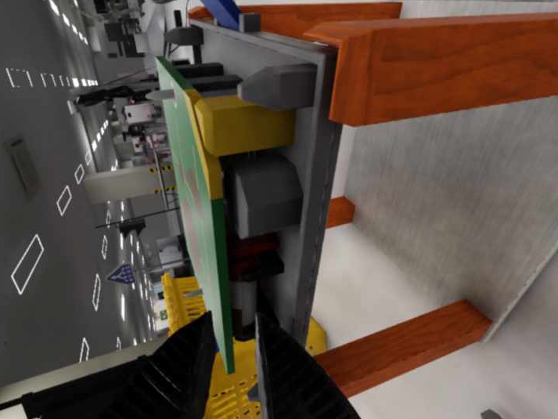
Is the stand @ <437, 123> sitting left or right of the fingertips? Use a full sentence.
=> With respect to the fingers, the stand @ <437, 123> is located on the right.
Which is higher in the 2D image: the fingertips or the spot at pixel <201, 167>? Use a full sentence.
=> The spot at pixel <201, 167> is higher in the 2D image.
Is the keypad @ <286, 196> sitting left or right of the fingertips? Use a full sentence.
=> With respect to the fingers, the keypad @ <286, 196> is located on the right.
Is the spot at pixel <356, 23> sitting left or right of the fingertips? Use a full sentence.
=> With respect to the fingers, the spot at pixel <356, 23> is located on the right.
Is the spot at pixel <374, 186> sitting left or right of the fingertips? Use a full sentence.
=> With respect to the fingers, the spot at pixel <374, 186> is located on the right.
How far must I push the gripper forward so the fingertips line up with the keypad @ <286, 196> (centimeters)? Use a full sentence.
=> The approach-axis offset between the TCP and the keypad @ <286, 196> is 0.9 centimeters.
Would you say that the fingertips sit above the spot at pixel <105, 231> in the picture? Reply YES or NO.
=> NO.
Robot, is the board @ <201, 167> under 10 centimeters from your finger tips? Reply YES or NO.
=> YES
